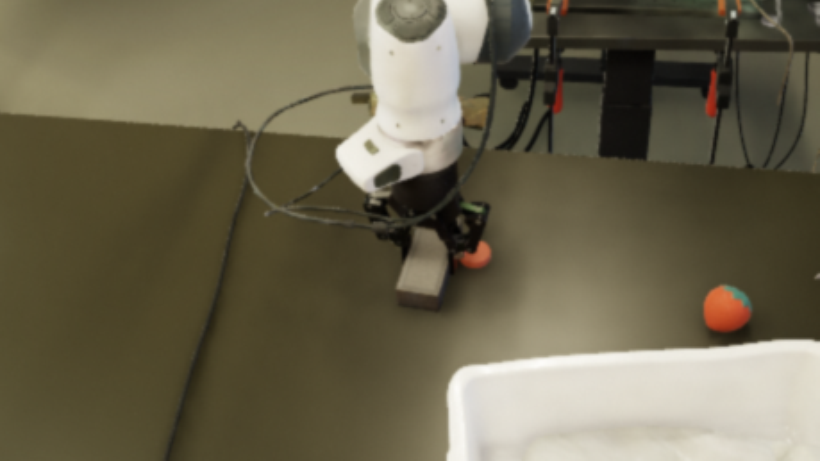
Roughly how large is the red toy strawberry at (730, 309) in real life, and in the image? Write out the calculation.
Actual span ≈ 4.7 cm
Edges: (704, 309), (751, 309)
Apparent span = 751 - 704 = 47 px
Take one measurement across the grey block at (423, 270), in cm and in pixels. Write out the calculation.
Actual span ≈ 5.5 cm
Edges: (403, 264), (450, 278)
Apparent span = √((450 - 403)² + (278 - 264)²) = 49 px
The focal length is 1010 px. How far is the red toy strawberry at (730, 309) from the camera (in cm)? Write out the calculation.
Depth = focal length · actual span / apparent span = 1010 · 4.7 / 47 = 101.0 cm
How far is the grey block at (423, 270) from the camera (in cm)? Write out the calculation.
Depth = focal length · actual span / apparent span = 1010 · 5.5 / 49 = 113.4 cm
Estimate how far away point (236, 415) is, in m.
1.05
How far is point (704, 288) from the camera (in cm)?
112.6
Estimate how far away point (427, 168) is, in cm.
103.0
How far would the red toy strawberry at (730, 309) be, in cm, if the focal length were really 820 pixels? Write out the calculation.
Depth = focal length · actual span / apparent span = 820 · 4.7 / 47 = 82.0 cm
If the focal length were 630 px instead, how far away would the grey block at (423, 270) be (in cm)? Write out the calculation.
Depth = focal length · actual span / apparent span = 630 · 5.5 / 49 = 70.7 cm
